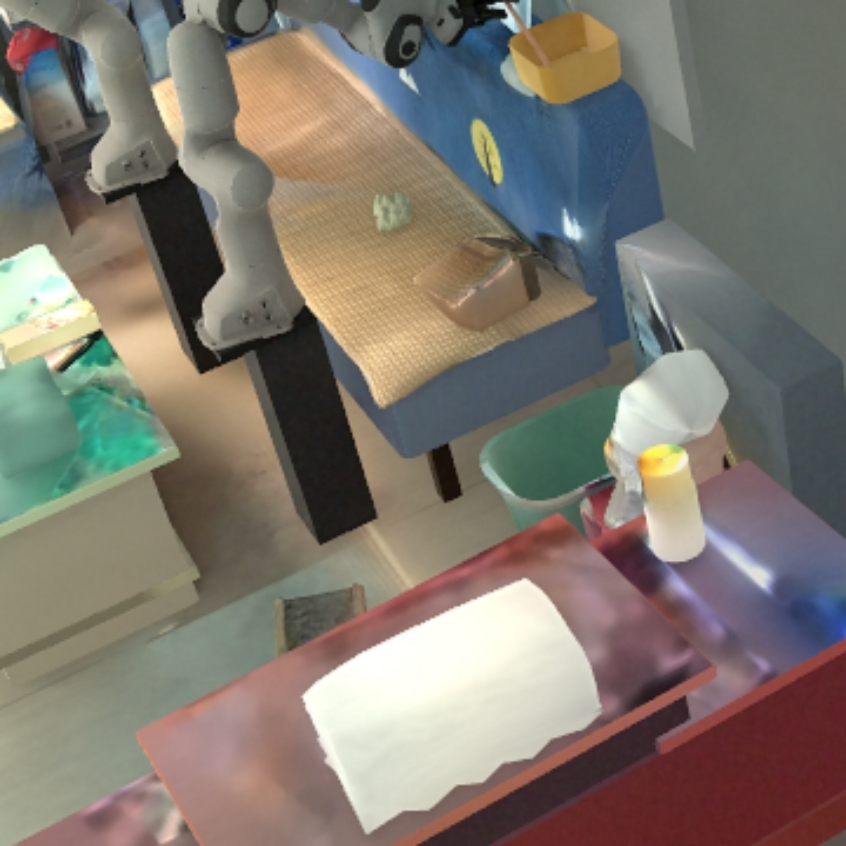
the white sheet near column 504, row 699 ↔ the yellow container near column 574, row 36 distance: 1.72 m
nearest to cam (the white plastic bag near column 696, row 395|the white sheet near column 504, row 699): The white sheet
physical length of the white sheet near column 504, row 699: 0.40 m
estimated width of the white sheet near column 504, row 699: 0.24 m
